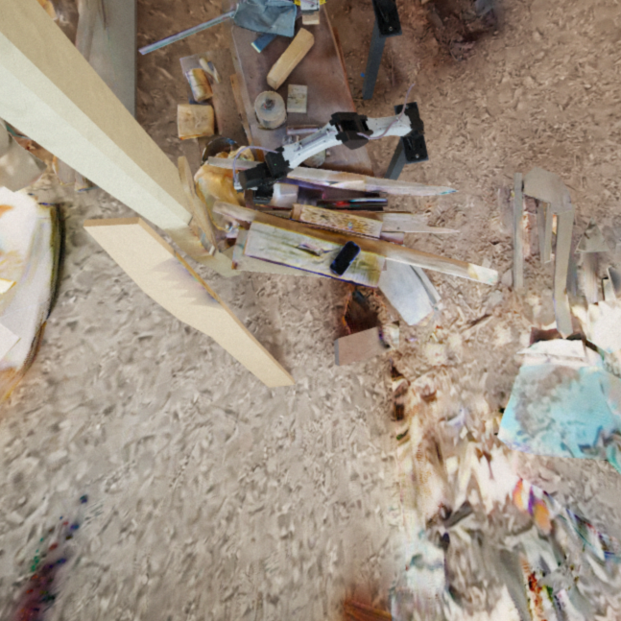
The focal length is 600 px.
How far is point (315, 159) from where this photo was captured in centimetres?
206.0

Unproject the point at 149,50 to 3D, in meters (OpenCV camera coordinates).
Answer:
(-0.563, -0.909, 2.087)

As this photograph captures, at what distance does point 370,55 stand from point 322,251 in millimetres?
997

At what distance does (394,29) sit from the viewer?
6.783ft

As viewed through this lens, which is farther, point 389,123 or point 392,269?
point 392,269

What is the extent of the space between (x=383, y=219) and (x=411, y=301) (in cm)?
83.7

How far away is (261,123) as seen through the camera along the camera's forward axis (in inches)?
81.29

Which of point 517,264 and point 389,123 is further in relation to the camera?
point 517,264

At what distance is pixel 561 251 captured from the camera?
255.4 centimetres

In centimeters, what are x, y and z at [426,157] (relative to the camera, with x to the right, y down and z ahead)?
(40.3, -53.1, 205.4)

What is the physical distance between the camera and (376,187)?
6.669ft

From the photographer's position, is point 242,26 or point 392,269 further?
point 392,269

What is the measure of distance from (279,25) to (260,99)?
0.969ft

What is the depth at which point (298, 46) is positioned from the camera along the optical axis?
2024 millimetres

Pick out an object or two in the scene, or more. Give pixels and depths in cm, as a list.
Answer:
- medium rough wooden plank [314, 215]: 198.8 cm
- blue-grey cloth rag [267, 12]: 208.1 cm
- large rough wooden plank [316, 256]: 194.5 cm
- long thin wooden strip [354, 183]: 203.1 cm
- square wood chunk [190, 114]: 213.9 cm
- long wooden plank [483, 277]: 195.7 cm

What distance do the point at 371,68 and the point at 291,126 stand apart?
695mm

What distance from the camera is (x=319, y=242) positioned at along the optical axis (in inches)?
76.56

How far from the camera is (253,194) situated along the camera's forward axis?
1.954 metres
